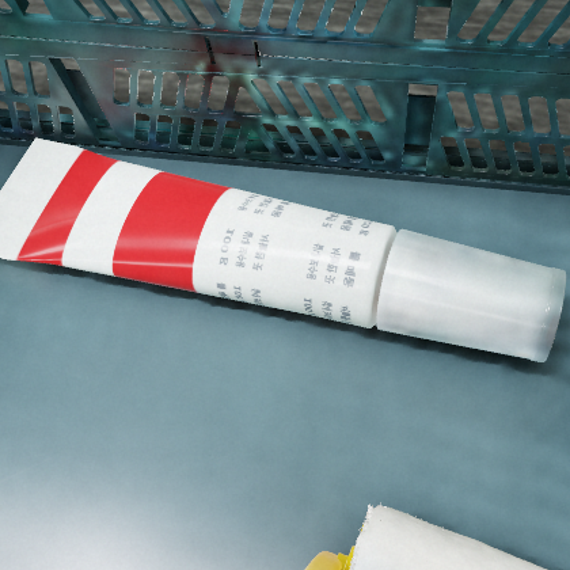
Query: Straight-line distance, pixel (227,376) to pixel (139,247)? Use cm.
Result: Roughly 5.3 centimetres
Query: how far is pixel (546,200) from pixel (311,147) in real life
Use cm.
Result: Roughly 9.3 centimetres
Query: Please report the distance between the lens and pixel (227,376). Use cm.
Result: Roughly 21.6 centimetres
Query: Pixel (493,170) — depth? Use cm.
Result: Roughly 23.2 centimetres
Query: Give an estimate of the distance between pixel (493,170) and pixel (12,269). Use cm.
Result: Roughly 18.3 centimetres
